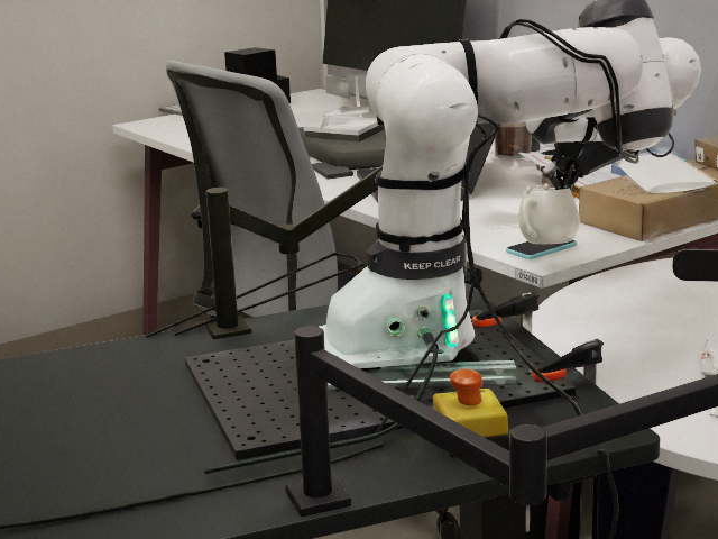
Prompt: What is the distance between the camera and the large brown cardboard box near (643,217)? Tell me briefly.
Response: Looking through the camera, the large brown cardboard box near (643,217) is about 2.48 m away.

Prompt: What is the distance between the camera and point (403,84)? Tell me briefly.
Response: Looking through the camera, point (403,84) is about 1.50 m away.

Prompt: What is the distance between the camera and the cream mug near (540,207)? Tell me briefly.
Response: Looking through the camera, the cream mug near (540,207) is about 2.29 m away.

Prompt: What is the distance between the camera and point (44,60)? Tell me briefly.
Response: Looking through the camera, point (44,60) is about 3.66 m away.

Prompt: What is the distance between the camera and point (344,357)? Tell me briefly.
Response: Looking through the camera, point (344,357) is about 1.61 m away.

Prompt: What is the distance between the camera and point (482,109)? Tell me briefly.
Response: Looking through the camera, point (482,109) is about 1.61 m away.

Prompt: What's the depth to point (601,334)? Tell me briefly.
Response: The camera sees point (601,334) at a depth of 2.05 m.

